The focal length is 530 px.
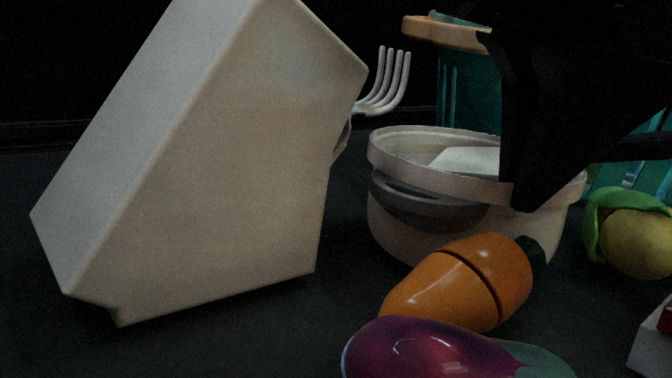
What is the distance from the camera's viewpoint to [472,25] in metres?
0.349

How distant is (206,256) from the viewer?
211mm

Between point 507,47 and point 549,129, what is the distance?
41 millimetres

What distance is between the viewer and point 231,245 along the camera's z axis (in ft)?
0.712

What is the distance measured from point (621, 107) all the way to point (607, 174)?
0.206 m

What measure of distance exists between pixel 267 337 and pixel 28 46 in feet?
0.991

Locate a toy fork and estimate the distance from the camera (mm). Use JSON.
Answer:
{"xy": [366, 107], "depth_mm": 242}

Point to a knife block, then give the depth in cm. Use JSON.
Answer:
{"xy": [122, 233], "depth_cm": 18.7}

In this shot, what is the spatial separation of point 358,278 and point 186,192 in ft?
0.344

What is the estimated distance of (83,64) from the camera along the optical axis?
1.324 feet

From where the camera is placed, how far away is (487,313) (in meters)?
0.209

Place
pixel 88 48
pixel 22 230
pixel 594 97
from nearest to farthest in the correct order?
pixel 594 97 < pixel 22 230 < pixel 88 48

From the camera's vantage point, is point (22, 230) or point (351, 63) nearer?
point (351, 63)

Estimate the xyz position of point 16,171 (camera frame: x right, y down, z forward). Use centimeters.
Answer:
(-21.0, -1.1, 34.6)

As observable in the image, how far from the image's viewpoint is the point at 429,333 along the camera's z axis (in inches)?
6.41

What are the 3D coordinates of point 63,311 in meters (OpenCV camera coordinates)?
(-0.110, 0.049, 0.213)

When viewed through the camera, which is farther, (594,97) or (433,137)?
(433,137)

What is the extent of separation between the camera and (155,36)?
0.765 ft

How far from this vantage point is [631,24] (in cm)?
15.4
